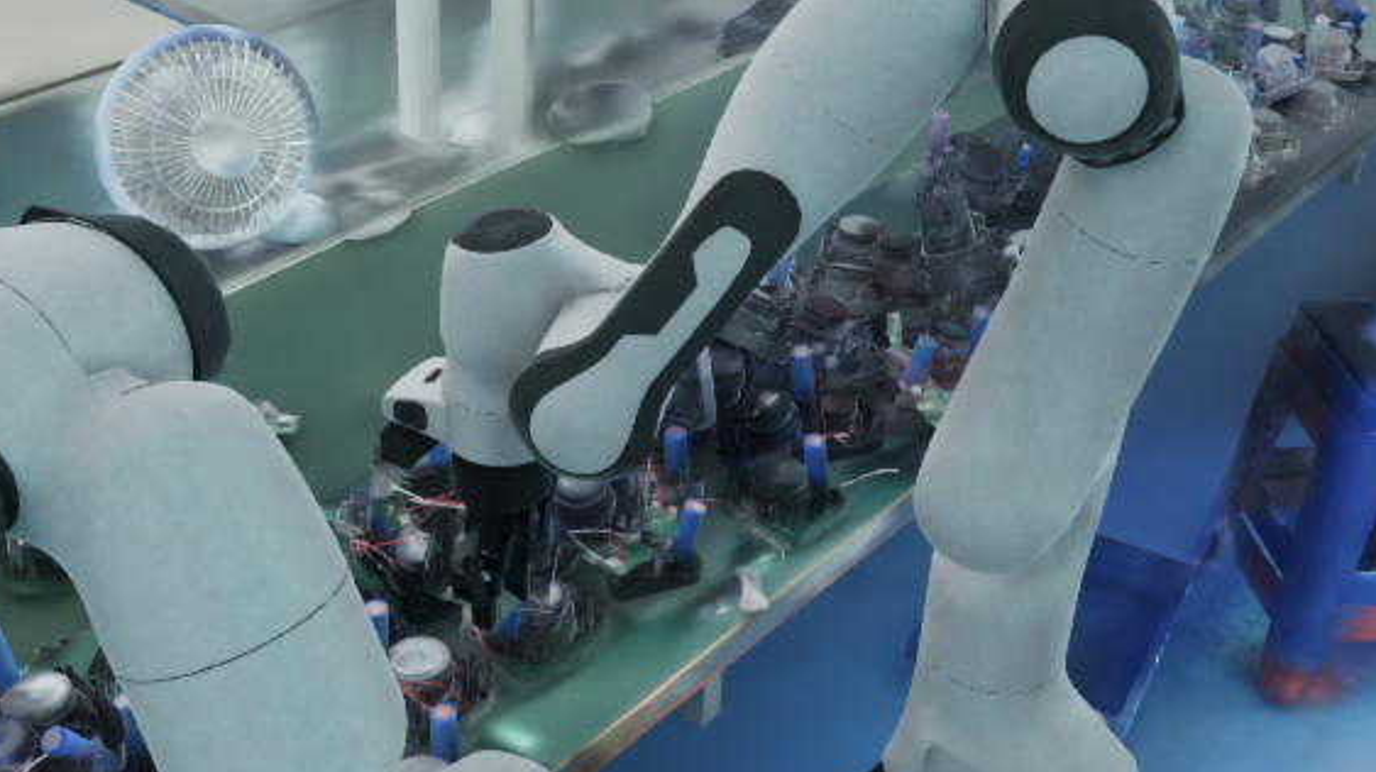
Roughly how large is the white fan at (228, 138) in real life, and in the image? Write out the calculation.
Actual size ≈ 25.5 cm
Endpoints: (95, 162), (319, 122)
Size in the image = sqrt((319 - 95)^2 + (162 - 122)^2) = 228 px
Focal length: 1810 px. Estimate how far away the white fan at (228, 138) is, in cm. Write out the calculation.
Distance = focal length * actual size / size in the image = 1810 * 25.5 / 228 = 202.4 cm
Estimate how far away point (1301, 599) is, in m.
2.589
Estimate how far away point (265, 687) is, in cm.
76.4
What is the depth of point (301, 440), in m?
1.816
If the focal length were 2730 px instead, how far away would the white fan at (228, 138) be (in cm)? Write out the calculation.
Distance = focal length * actual size / size in the image = 2730 * 25.5 / 228 = 305.3 cm
